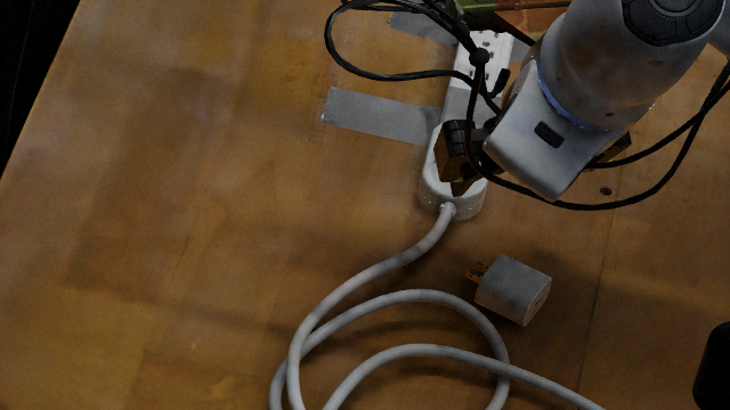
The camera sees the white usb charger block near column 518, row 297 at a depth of 2.13 metres.
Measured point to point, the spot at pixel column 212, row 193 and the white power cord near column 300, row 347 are 0.19 metres apart.
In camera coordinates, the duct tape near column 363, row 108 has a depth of 2.30 metres.
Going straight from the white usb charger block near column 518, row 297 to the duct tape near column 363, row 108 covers 0.25 metres.
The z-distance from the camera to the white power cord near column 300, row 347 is 2.06 metres.
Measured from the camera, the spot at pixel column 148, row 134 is 2.24 metres away.
